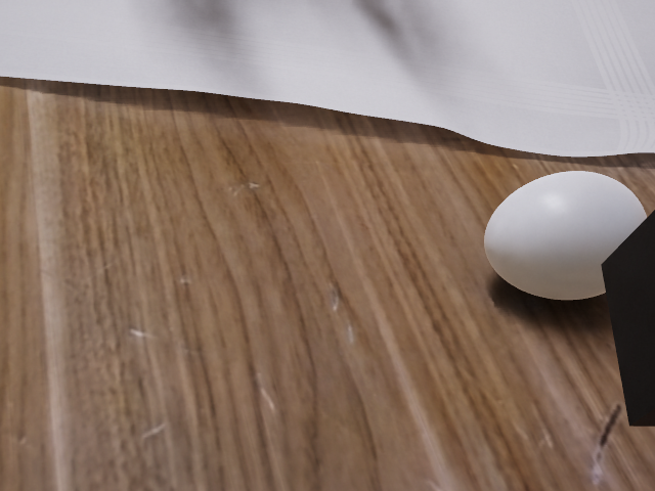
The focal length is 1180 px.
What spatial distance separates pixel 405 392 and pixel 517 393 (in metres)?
0.037

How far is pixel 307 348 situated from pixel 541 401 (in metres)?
0.076

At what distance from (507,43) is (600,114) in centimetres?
6.6

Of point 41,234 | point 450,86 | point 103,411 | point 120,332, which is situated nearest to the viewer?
point 103,411

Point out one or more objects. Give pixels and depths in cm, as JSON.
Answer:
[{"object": "white egg", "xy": [520, 244], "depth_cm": 39.1}]

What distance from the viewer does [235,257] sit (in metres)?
0.404

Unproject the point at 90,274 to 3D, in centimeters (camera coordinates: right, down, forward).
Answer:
(-7.7, 0.9, 38.5)

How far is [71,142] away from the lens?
1.444 ft

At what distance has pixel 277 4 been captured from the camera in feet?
1.814

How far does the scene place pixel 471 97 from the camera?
1.682 ft

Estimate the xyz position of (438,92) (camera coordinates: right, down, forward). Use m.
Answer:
(0.048, -0.066, 0.510)

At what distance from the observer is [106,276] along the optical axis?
38.5 centimetres

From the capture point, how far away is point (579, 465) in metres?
0.355

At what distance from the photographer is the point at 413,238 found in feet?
1.411

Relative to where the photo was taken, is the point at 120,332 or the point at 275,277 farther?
the point at 275,277

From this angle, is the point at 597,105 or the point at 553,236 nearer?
the point at 553,236

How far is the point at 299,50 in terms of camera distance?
519 mm

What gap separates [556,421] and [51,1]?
0.960 ft
